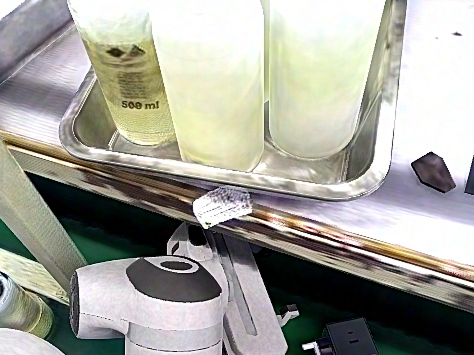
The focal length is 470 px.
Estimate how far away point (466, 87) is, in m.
0.416
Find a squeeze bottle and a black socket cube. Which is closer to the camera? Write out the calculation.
Squeeze bottle: pixel (192, 52), depth ≈ 28.2 cm
Black socket cube: pixel (346, 352), depth ≈ 63.9 cm
Compare the depths: 28.2 < 63.9
Answer: squeeze bottle
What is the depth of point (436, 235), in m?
0.347
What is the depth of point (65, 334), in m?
0.778
